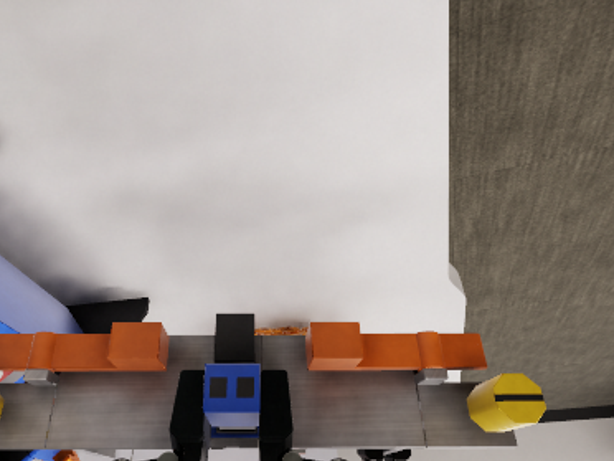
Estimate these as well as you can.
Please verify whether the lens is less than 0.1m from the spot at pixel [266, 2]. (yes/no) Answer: No.
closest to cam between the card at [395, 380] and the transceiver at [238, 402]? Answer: I'd say the transceiver.
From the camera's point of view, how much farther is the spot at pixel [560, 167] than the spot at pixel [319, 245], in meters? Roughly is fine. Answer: Looks like 1.10m.
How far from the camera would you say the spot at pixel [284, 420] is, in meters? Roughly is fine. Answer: Depth: 0.11m.
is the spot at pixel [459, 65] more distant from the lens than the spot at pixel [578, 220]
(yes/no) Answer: No.
